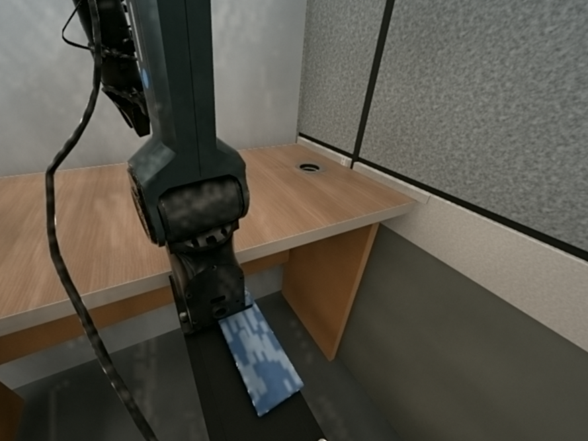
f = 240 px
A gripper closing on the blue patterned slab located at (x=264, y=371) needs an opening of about 5 cm.
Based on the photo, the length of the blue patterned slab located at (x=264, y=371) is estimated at 9 cm.
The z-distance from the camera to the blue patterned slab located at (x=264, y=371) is 23 cm.
